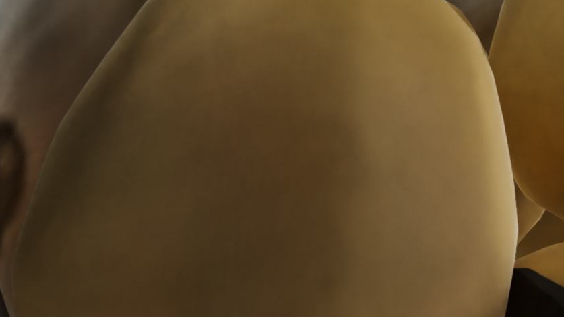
Checking alignment with the spot at (560,156): does the arm go left or right? -> right
How far ahead of the fingertips is the spot at (560,156), measured along the gripper's pointing direction? -> 2.7 centimetres
